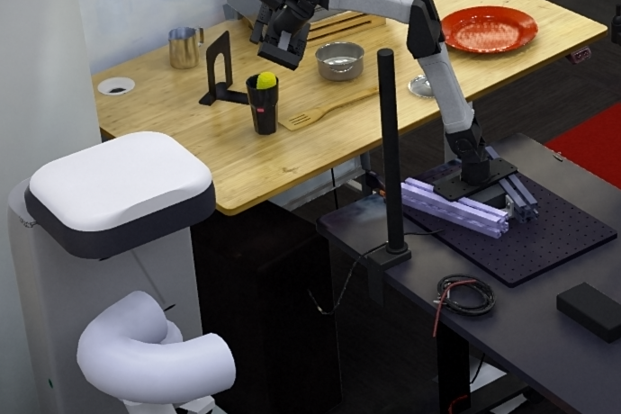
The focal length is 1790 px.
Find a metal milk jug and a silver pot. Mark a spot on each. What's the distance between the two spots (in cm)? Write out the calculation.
Metal milk jug: at (182, 50), depth ≈ 446.4 cm
Silver pot: at (345, 62), depth ≈ 447.1 cm
Difference across the image ≈ 40.7 cm
Depth difference = 447.1 - 446.4 = 0.7 cm
Straight-line distance = √(difference across the image² + depth difference²) = √(40.7² + 0.7²) = 40.7 cm
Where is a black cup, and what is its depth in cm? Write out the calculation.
Location: (263, 107)
Opposite edges: (250, 104), (278, 104)
Size in pixels = 278 - 250 = 28 px
Actual size ≈ 6.4 cm
Depth = focal length × actual size / size in pixels = 1790 × 6.4 / 28 = 409.1 cm
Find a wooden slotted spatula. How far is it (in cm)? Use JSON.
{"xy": [304, 119], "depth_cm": 422.6}
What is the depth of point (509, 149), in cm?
425.0
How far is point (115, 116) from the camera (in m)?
4.300
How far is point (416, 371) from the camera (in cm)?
471.8
